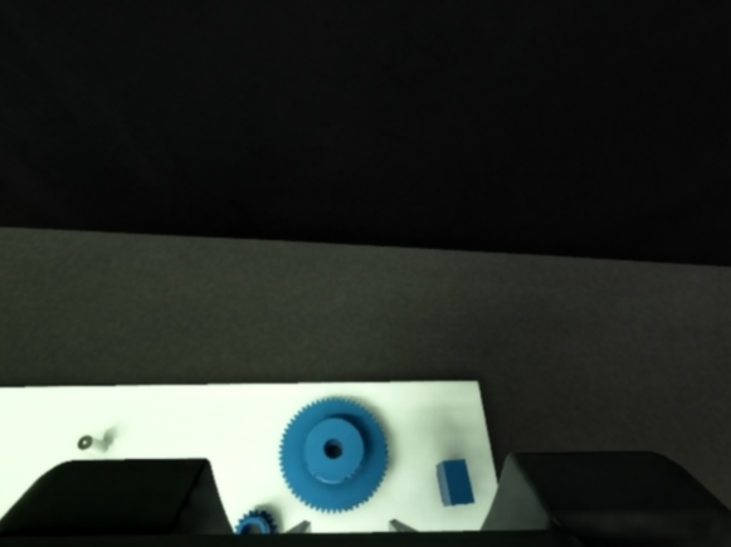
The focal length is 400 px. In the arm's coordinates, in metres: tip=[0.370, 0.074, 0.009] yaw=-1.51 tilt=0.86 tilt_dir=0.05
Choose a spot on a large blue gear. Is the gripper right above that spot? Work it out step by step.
Large blue gear: pixel (298, 463)
Spot straight below the gripper: (344, 529)
Offset right in the picture: about -0.025 m
Offset up in the picture: about 0.033 m
Picture right, in the arm's axes = (cos(yaw), sin(yaw)) = (cos(-1.51), sin(-1.51)) = (0.061, -0.998)
Picture up, in the arm's axes = (-sin(yaw), cos(yaw)) = (0.998, 0.061)
Move = offset right * picture right + offset up * picture up = -0.025 * (0.061, -0.998) + 0.033 * (0.998, 0.061) = (0.031, 0.027) m
New position = tip + move = (0.370, 0.074) + (0.031, 0.027) = (0.401, 0.101) m
Length of the move = sqrt(0.031^2 + 0.027^2) = 0.041 m
Lined up (within 0.02 m)? 0.041 >= 0.02, so no
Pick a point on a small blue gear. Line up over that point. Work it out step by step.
Small blue gear: pixel (258, 514)
Spot straight below the gripper: (344, 529)
Offset right in the picture: about -0.046 m
Offset up in the picture: about 0.007 m
Picture right, in the arm's axes = (cos(yaw), sin(yaw)) = (cos(-1.51), sin(-1.51)) = (0.061, -0.998)
Picture up, in the arm's axes = (-sin(yaw), cos(yaw)) = (0.998, 0.061)
Move = offset right * picture right + offset up * picture up = -0.046 * (0.061, -0.998) + 0.007 * (0.998, 0.061) = (0.004, 0.046) m
New position = tip + move = (0.370, 0.074) + (0.004, 0.046) = (0.374, 0.120) m
Length of the move = sqrt(0.004^2 + 0.046^2) = 0.046 m
Lined up before moving (within 0.02 m)? 0.046 >= 0.02, so no
